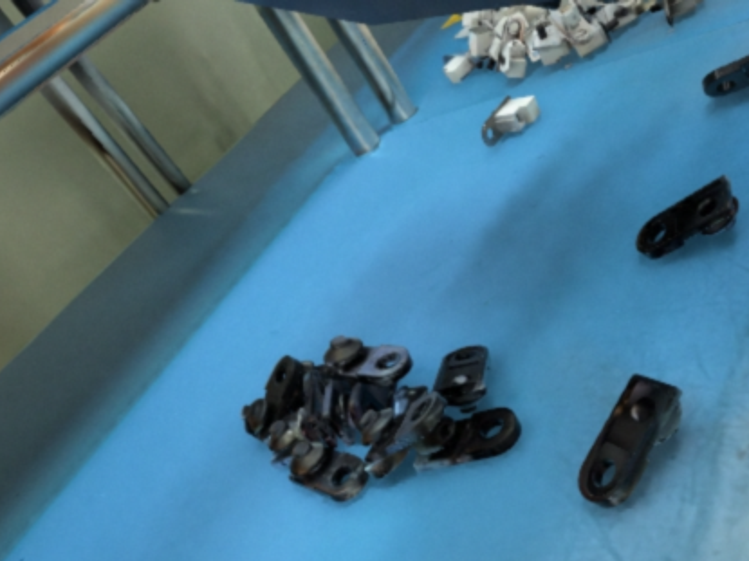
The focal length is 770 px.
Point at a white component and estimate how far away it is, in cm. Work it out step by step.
Location: (506, 62)
Edge pixels: (511, 16), (511, 77)
Size in the image = 77 - 16 = 61 px
Physical size ≈ 4.3 cm
Depth = focal length × physical size / size in the image = 770 × 4.3 / 61 = 54.3 cm
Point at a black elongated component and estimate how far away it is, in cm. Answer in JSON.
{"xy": [444, 439], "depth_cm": 29.6}
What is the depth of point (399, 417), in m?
0.315
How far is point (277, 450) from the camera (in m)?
0.355
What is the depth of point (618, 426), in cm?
25.4
